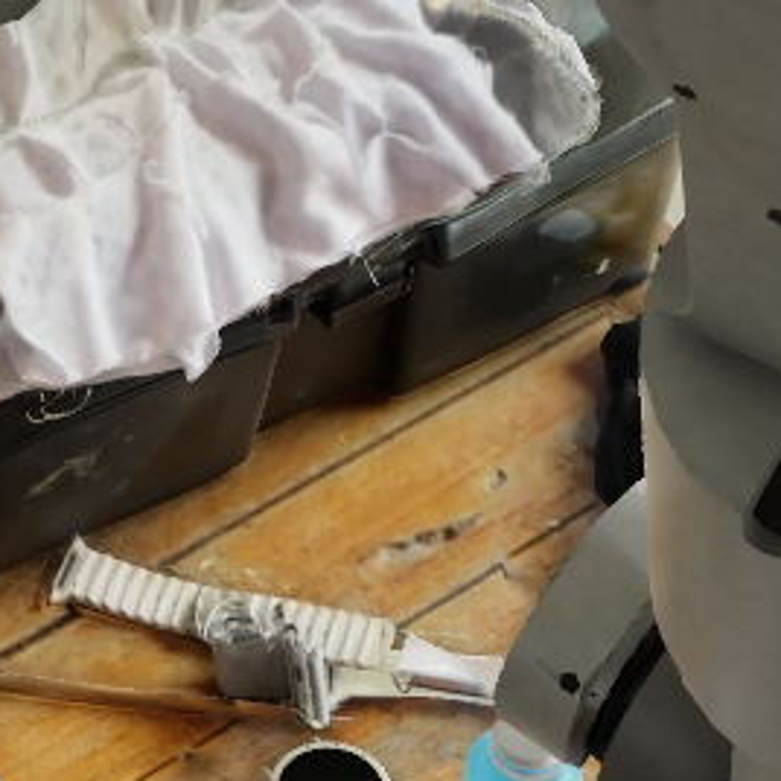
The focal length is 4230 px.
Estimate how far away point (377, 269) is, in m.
1.584
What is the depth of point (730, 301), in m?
0.669
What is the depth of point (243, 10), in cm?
152.4
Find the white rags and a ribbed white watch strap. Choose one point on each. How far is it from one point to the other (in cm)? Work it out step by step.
White rags: pixel (164, 217), depth ~ 150.9 cm
Ribbed white watch strap: pixel (185, 601), depth ~ 161.0 cm
Gap in the image plane ~ 14.0 cm
Depth gap = 161.0 - 150.9 = 10.1 cm
Straight-line distance = sqrt(gap in the image plane**2 + depth gap**2) = sqrt(14.0**2 + 10.1**2) = 17.3 cm
